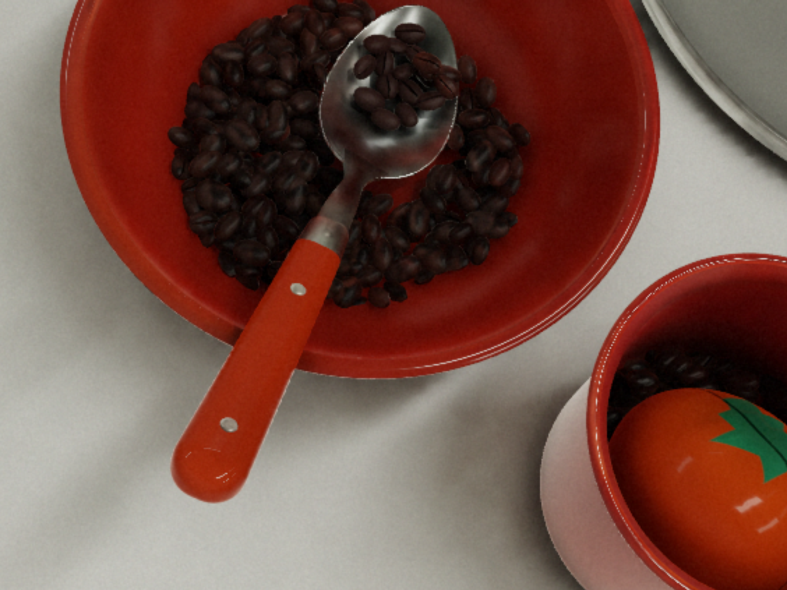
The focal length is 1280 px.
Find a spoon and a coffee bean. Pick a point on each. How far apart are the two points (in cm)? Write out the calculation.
Spoon: at (203, 454), depth ≈ 27.7 cm
Coffee bean: at (399, 268), depth ≈ 38.2 cm
Difference across the image ≈ 6.2 cm
Depth difference = 38.2 - 27.7 = 10.5 cm
Total distance = sqrt(difference across the image^2 + depth difference^2) = sqrt(6.2^2 + 10.5^2) = 12.2 cm
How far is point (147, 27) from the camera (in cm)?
36.9
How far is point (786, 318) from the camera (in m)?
0.338
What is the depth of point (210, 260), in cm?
37.0
